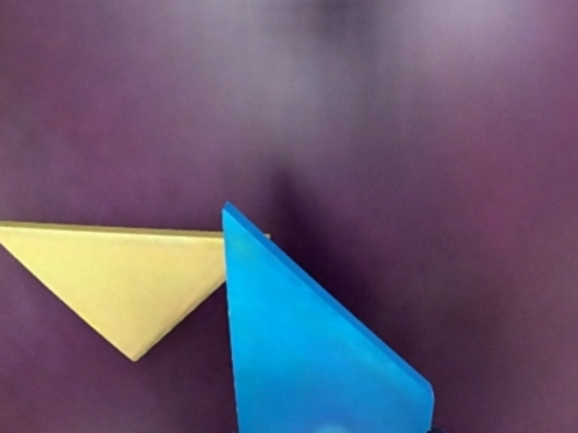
How far away does pixel x=352, y=276 sit from the point where this was shot?
Answer: It's 5.2 in away.
Which of the yellow triangle at x=152, y=268 and the blue parallelogram at x=296, y=360 is at the greater distance from the camera?
Answer: The yellow triangle is the farther one.
Could you work out the distance between the yellow triangle at x=152, y=268 and the blue parallelogram at x=296, y=360?
Answer: Approximately 1.9 in.
How far away from the viewer does pixel x=22, y=137 sit?
Answer: About 5.0 in from the camera.
depth of pixel x=375, y=196
Answer: Roughly 5.0 in from the viewpoint.
